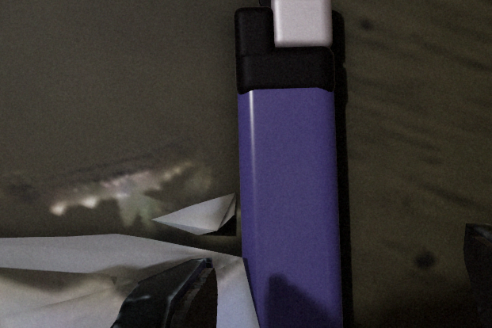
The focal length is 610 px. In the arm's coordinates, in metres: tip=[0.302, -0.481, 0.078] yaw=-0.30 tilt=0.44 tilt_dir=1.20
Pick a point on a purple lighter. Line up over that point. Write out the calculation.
Purple lighter: pixel (293, 181)
Spot straight below the gripper: (321, 238)
Error right in the picture ~ -0.006 m
Error up in the picture ~ 0.012 m
Picture right, in the arm's axes = (cos(yaw), sin(yaw)) = (cos(-0.30), sin(-0.30)) = (0.955, -0.296)
Picture up, in the arm's axes = (-sin(yaw), cos(yaw)) = (0.296, 0.955)
Move = error right * picture right + error up * picture up = -0.006 * (0.955, -0.296) + 0.012 * (0.296, 0.955) = (-0.002, 0.013) m
Target = tip + move = (0.302, -0.481) + (-0.002, 0.013) = (0.300, -0.468) m
Distance to move = sqrt((-0.002)**2 + 0.013**2) = 0.013 m
Already lined up (within 0.02 m)? 0.013 < 0.02, so yes
